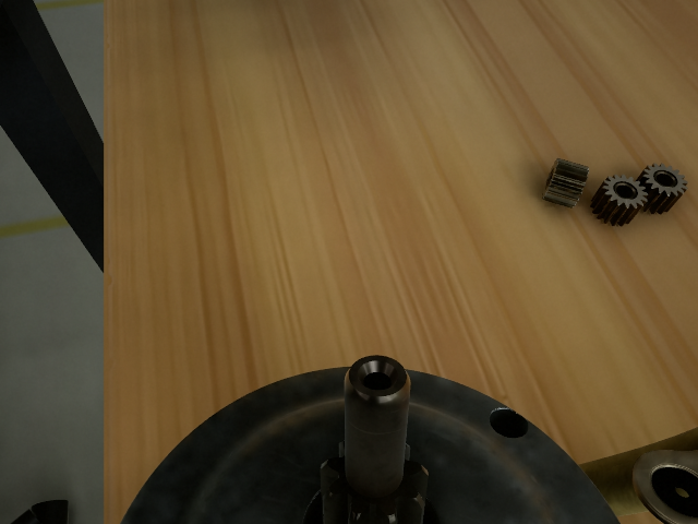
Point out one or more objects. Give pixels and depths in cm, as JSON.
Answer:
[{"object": "small metal planet gear", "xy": [623, 209], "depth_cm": 21.4}]

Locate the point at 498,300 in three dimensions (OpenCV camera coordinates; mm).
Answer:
(58, 15, 202)

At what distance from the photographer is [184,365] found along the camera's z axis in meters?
0.184

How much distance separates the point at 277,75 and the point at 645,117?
0.187m

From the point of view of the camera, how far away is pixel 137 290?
199 millimetres

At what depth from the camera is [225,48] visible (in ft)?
0.919

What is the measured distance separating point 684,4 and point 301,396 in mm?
360

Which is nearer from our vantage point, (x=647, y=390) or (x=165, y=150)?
(x=647, y=390)

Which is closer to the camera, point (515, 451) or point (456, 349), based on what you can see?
point (515, 451)

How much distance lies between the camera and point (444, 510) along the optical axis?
0.065 meters

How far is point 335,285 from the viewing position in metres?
0.203

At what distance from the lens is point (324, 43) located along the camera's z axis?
11.24 inches

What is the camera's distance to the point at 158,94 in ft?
0.850

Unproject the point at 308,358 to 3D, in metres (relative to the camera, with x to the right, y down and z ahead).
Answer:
(-0.015, 0.034, 0.187)

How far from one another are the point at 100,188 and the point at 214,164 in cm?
32.4

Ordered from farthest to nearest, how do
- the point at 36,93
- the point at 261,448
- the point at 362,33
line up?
the point at 36,93, the point at 362,33, the point at 261,448

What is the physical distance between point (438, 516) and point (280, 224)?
166mm

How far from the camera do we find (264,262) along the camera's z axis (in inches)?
8.19
